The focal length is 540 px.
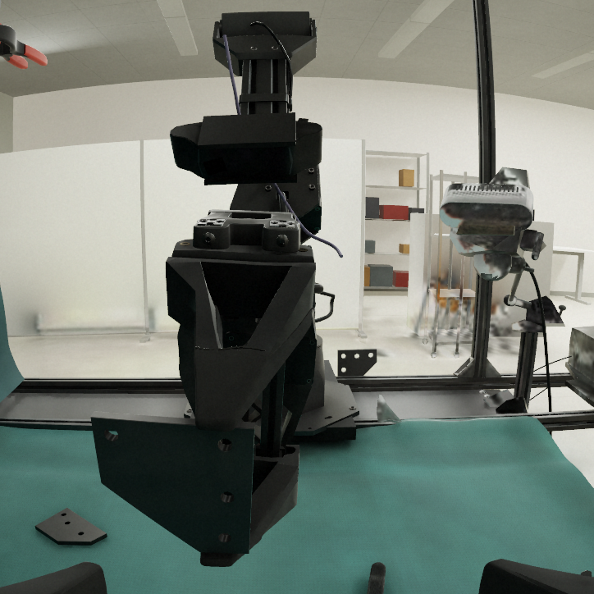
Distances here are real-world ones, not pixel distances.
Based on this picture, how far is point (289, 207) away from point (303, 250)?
13.2 centimetres

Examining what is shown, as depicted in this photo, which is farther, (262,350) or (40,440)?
(40,440)

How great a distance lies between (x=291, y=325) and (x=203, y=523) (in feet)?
0.259

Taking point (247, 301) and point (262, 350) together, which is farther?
point (247, 301)

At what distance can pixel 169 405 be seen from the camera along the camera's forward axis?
70.7 centimetres

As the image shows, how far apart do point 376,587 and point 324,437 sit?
25.0 centimetres

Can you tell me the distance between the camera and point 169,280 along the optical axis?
0.211 meters

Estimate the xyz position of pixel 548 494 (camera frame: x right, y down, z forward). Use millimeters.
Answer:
(250, 187, 461)

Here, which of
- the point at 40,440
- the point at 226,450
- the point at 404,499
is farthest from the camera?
the point at 40,440

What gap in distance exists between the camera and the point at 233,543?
17.9cm

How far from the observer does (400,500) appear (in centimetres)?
46.2

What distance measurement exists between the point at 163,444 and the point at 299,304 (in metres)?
0.072

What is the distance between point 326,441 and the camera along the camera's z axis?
575 millimetres

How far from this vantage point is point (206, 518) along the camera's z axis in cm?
17.5

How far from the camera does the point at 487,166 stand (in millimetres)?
736

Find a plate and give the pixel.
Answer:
(141, 463)

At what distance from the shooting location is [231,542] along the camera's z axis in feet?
0.587

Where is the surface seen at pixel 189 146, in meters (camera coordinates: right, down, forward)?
(-0.062, -0.089, 0.303)
